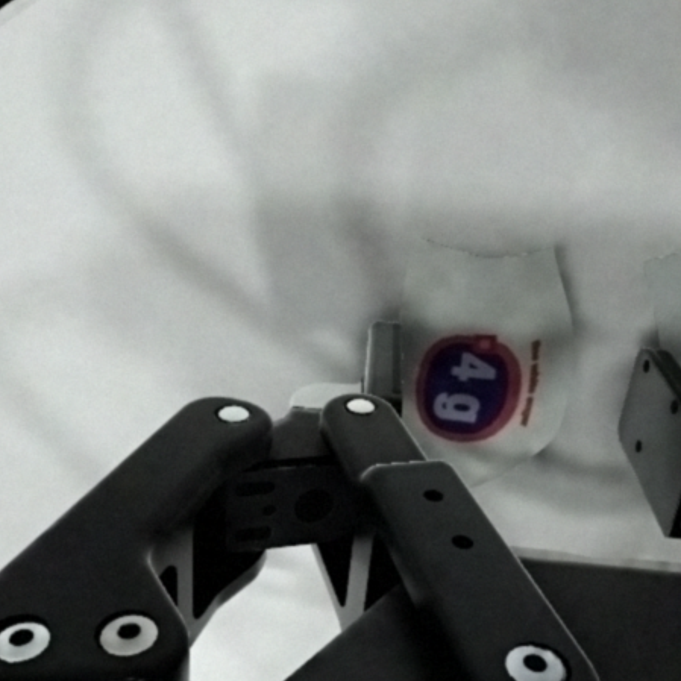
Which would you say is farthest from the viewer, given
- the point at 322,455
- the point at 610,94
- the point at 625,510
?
the point at 625,510

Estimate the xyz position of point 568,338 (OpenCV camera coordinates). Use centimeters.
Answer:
(4.7, 0.0, 16.4)

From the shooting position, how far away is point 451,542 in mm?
89

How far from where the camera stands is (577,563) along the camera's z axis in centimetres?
9.8

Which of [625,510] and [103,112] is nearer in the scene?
[103,112]

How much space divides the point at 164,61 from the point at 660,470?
118mm

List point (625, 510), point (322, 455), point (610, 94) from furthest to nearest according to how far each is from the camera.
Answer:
1. point (625, 510)
2. point (610, 94)
3. point (322, 455)

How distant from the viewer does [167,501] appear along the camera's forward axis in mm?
99

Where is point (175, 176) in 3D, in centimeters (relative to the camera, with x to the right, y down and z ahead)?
(-3.2, -3.2, 16.0)

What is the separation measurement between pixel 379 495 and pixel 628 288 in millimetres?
89

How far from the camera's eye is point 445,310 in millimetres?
164

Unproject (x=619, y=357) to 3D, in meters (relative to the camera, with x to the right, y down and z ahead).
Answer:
(0.059, 0.004, 0.169)

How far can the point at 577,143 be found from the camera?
0.498 feet

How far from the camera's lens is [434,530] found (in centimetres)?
9.0

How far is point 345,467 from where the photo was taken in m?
0.112

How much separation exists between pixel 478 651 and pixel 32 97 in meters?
0.131

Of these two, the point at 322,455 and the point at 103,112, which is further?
the point at 103,112

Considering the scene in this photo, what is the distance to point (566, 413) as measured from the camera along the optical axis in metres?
0.175

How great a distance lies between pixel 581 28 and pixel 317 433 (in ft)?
0.284

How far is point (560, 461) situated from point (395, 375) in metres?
0.060

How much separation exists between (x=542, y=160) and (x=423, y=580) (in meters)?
0.096

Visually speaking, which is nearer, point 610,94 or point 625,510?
point 610,94

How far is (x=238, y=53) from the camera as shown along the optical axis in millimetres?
150
